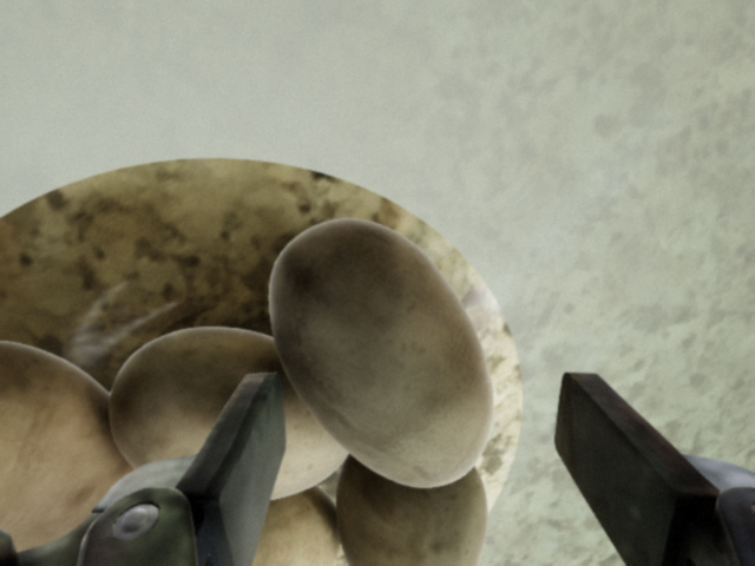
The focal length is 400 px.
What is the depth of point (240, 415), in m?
0.076
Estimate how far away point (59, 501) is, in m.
0.099
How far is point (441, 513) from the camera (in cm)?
12.8
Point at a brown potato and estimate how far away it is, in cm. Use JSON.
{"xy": [328, 310], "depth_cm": 8.4}
